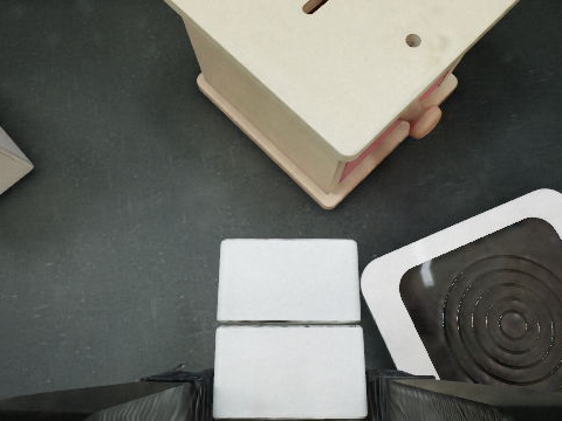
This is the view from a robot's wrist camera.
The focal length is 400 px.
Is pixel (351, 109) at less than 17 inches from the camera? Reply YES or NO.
YES
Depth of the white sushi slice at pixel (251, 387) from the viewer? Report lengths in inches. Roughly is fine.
approx. 4 inches
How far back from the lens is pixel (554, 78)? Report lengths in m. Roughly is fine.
approx. 0.33 meters
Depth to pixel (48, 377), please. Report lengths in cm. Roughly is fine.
approx. 28 centimeters
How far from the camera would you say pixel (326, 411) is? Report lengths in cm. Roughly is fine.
approx. 10 centimeters
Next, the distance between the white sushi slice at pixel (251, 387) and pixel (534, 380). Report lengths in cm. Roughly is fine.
approx. 22 centimeters
